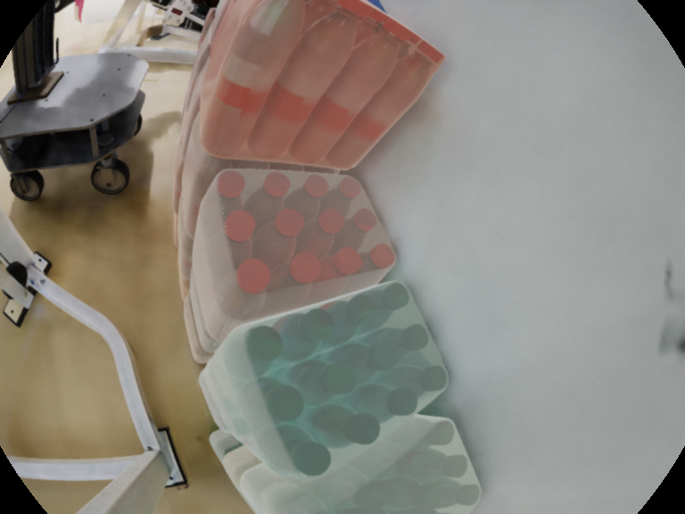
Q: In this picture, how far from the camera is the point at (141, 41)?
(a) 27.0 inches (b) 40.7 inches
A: (b) 40.7 inches
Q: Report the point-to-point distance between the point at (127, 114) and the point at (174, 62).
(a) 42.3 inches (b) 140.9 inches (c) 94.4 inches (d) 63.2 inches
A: (a) 42.3 inches
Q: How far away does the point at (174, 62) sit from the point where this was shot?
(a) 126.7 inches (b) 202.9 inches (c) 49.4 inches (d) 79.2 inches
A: (c) 49.4 inches
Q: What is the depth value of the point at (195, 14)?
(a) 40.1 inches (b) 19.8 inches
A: (a) 40.1 inches
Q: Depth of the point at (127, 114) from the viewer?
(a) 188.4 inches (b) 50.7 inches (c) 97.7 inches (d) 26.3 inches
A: (d) 26.3 inches
